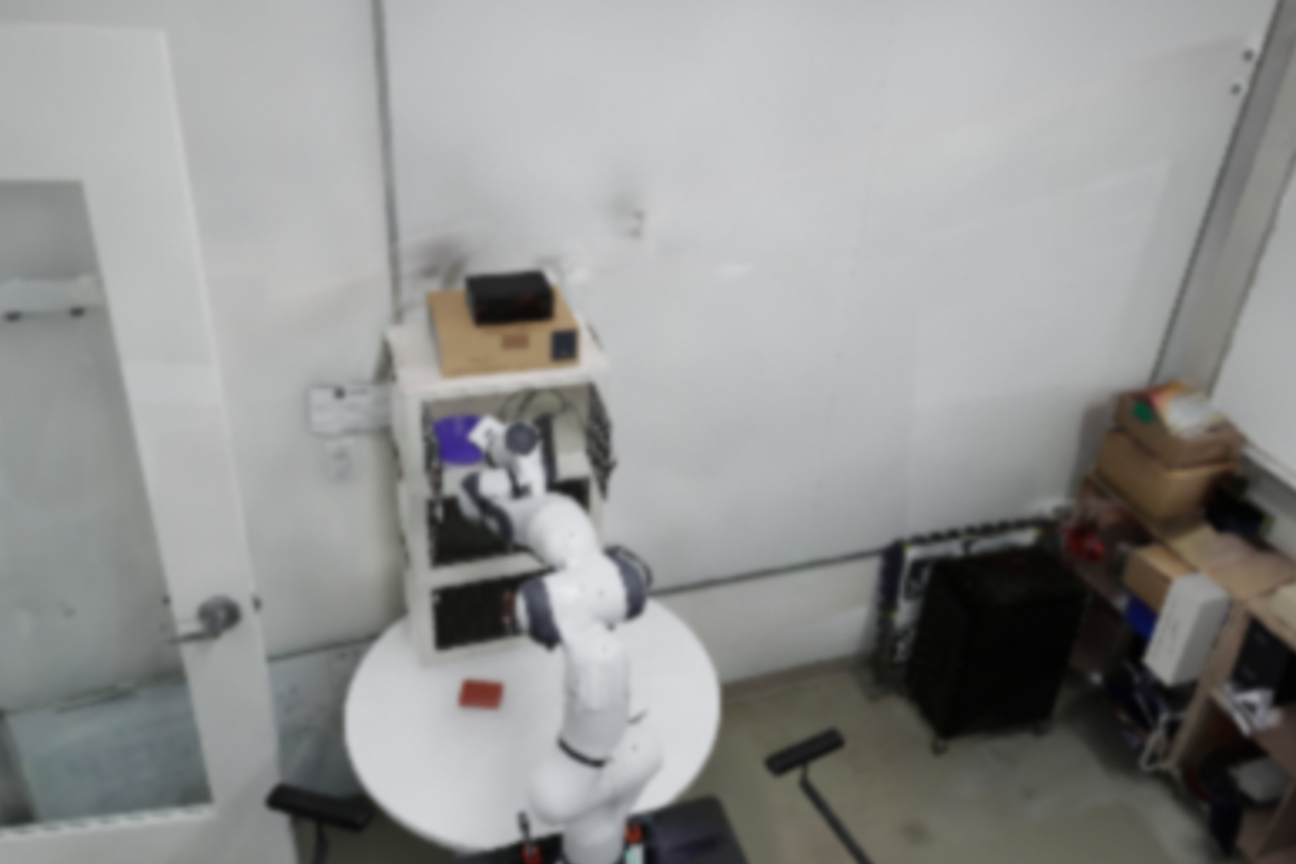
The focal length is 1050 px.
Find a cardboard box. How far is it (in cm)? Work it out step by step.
Position in the image: (453, 339)
Edge pixels: (428, 336), (578, 322)
Span in pixels = sqrt((578 - 428)**2 + (336 - 322)**2) = 151 px
Physical span ~ 33.0 cm
Depth = focal length * physical span / span in pixels = 1050 * 33.0 / 151 = 229.5 cm
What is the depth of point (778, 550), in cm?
333.0
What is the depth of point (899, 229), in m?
2.882
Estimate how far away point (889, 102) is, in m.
2.675
